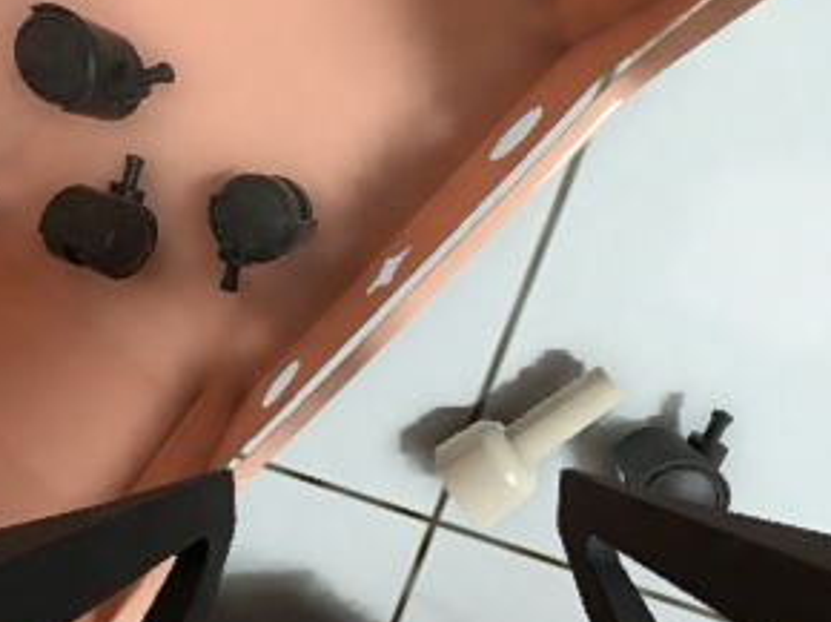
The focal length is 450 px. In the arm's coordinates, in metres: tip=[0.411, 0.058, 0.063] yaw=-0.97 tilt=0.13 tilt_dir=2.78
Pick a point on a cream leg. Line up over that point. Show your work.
Cream leg: pixel (474, 480)
Going straight down, the gripper lands at: (420, 326)
Error right in the picture: about 0.025 m
Error up in the picture: about -0.057 m
Picture right, in the arm's axes = (cos(yaw), sin(yaw)) = (cos(-0.97), sin(-0.97)) = (0.565, -0.825)
Picture up, in the arm's axes = (-sin(yaw), cos(yaw)) = (0.825, 0.565)
Move = error right * picture right + error up * picture up = 0.025 * (0.565, -0.825) + (-0.057) * (0.825, 0.565) = (-0.033, -0.053) m
Goal = tip + move = (0.411, 0.058) + (-0.033, -0.053) = (0.378, 0.005) m
Distance to move = sqrt((-0.033)^2 + (-0.053)^2) = 0.062 m
Already lined up (within 0.02 m)? 0.062 >= 0.02, so no
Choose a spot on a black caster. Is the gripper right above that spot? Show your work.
Black caster: pixel (87, 210)
Going straight down, the gripper lands at: (420, 326)
Error right in the picture: about -0.139 m
Error up in the picture: about 0.056 m
Picture right, in the arm's axes = (cos(yaw), sin(yaw)) = (cos(-0.97), sin(-0.97)) = (0.565, -0.825)
Picture up, in the arm's axes = (-sin(yaw), cos(yaw)) = (0.825, 0.565)
Move = error right * picture right + error up * picture up = -0.139 * (0.565, -0.825) + 0.056 * (0.825, 0.565) = (-0.032, 0.146) m
Goal = tip + move = (0.411, 0.058) + (-0.032, 0.146) = (0.379, 0.204) m
Distance to move = sqrt((-0.032)^2 + 0.146^2) = 0.149 m
Lined up (within 0.02 m)? 0.149 >= 0.02, so no
